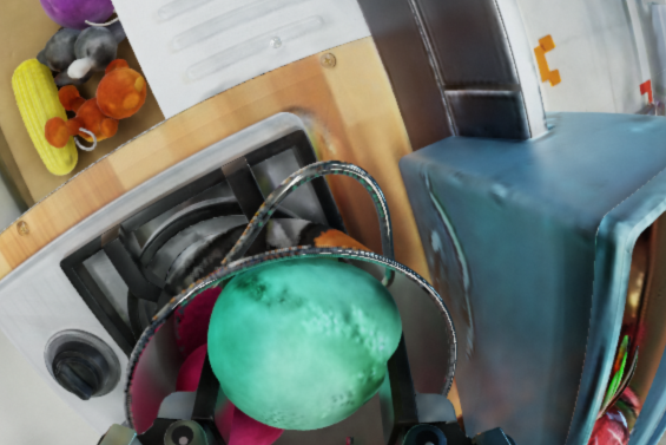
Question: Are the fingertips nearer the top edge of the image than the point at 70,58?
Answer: No.

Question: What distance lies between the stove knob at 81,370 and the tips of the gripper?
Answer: The gap is 0.136 meters.

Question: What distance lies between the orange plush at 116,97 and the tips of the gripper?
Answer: The gap is 0.188 meters.

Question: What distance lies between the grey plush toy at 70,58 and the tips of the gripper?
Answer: The gap is 0.241 meters.

